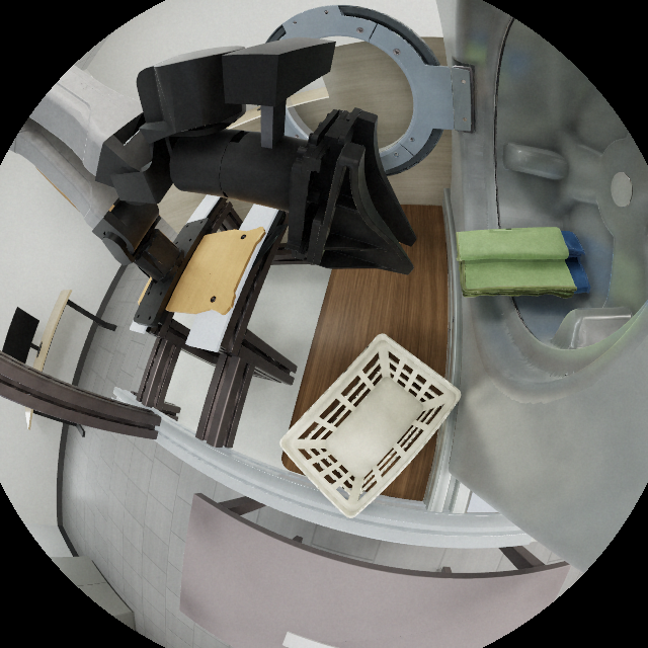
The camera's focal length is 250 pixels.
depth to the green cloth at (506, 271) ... 15.9 centimeters
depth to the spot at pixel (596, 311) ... 8.5 centimeters
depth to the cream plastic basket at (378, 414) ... 25.9 centimeters
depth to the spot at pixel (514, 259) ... 16.0 centimeters
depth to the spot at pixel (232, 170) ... 13.5 centimeters
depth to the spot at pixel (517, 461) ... 6.6 centimeters
